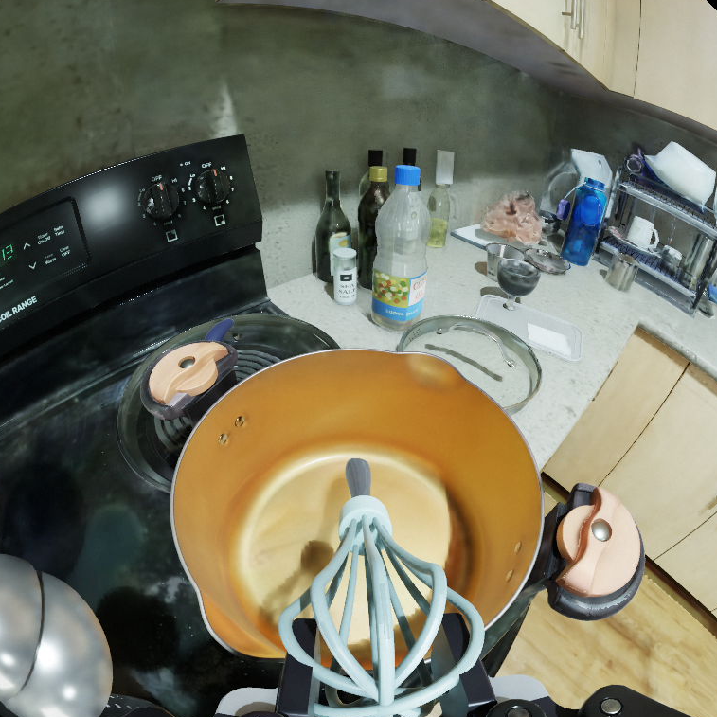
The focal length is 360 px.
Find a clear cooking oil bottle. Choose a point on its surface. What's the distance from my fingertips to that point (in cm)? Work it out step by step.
Where the fingertips would meet: at (376, 641), depth ~ 8.7 cm
Clear cooking oil bottle: at (401, 208), depth ~ 47.8 cm
Forward = object depth - fingertip depth = 47.8 - 8.7 = 39.1 cm
Right of the fingertips ~ 6.5 cm
Down from the fingertips ~ -33.3 cm
Straight-line distance = sqrt(forward**2 + right**2 + down**2) = sqrt(39.1**2 + 6.5**2 + (-33.3)**2) = 51.8 cm
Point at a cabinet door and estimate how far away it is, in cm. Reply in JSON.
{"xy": [672, 501], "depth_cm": 78.9}
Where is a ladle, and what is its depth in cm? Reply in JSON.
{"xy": [13, 613], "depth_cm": 6.4}
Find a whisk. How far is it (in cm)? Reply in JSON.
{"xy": [358, 528], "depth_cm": 15.5}
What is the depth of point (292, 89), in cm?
49.5
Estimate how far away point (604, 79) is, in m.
0.576
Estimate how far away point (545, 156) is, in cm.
113.0
